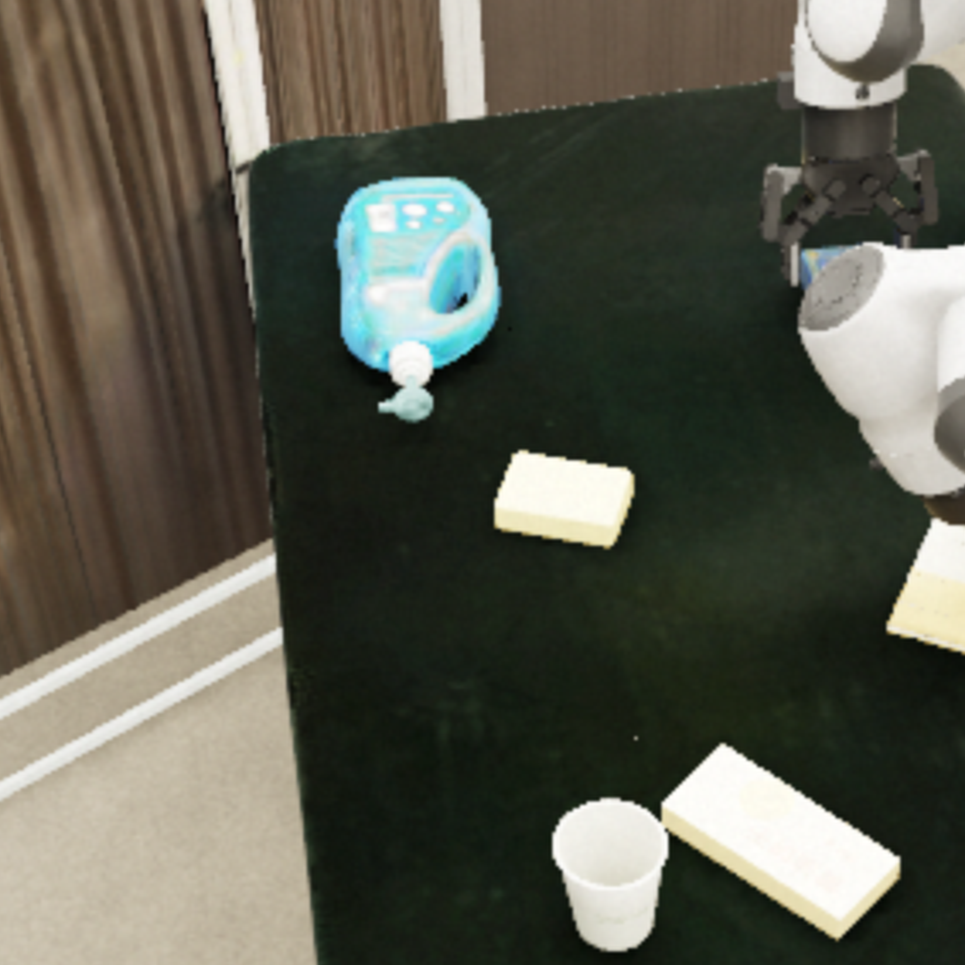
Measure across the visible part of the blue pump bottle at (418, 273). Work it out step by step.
Real span ≈ 13.6 cm
Edge pixels: (341, 277), (494, 270)
Span in the image = sqrt((494 - 341)^2 + (277 - 270)^2) = 153 px
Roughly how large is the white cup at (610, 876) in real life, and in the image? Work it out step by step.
Real span ≈ 10.0 cm
Edge pixels: (610, 802), (610, 951)
Span in the image = 951 - 802 = 149 px
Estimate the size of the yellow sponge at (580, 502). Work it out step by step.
Real span ≈ 10.3 cm
Edge pixels: (501, 489), (627, 510)
Span in the image = sqrt((627 - 501)^2 + (510 - 489)^2) = 128 px
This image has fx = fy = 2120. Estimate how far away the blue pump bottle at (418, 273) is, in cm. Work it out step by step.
Depth = focal length * real span / span in the image = 2120 * 13.6 / 153 = 188.4 cm
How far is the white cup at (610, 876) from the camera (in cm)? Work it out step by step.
Depth = focal length * real span / span in the image = 2120 * 10.0 / 149 = 142.3 cm
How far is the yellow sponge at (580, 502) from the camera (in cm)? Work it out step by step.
Depth = focal length * real span / span in the image = 2120 * 10.3 / 128 = 170.6 cm
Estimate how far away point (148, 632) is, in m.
2.504
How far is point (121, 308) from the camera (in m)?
2.209
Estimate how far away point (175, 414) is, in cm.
233.8
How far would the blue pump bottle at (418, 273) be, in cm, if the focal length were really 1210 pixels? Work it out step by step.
Depth = focal length * real span / span in the image = 1210 * 13.6 / 153 = 107.6 cm
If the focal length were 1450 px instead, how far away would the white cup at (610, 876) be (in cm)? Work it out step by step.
Depth = focal length * real span / span in the image = 1450 * 10.0 / 149 = 97.3 cm
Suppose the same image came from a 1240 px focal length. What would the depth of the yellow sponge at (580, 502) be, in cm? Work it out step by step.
Depth = focal length * real span / span in the image = 1240 * 10.3 / 128 = 99.8 cm
